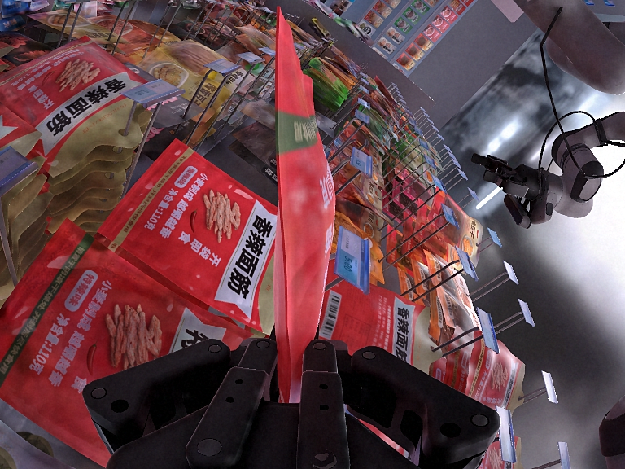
(1) What depth does the camera see the red snack packet at (308, 275) at?
Options: 1.3 inches | 2.2 inches | 0.8 inches | 3.8 inches
Solution: 3.8 inches
(2) More than 1.1 inches between the camera and the spot at pixel (246, 449)?
Options: No | Yes
Solution: Yes
(3) What's the as-the-crow-flies distance from the red snack packet at (308, 275) to the spot at pixel (246, 449)?
Options: 2.1 inches | 1.2 inches
Solution: 2.1 inches
(4) The spot at pixel (203, 195) is how far from the camera?
Options: 6.2 inches | 30.0 inches | 13.7 inches
Solution: 13.7 inches
(5) Straight-line distance, the spot at pixel (353, 278) to the spot at pixel (87, 351)?
Options: 3.0 inches | 5.5 inches | 10.0 inches
Solution: 10.0 inches
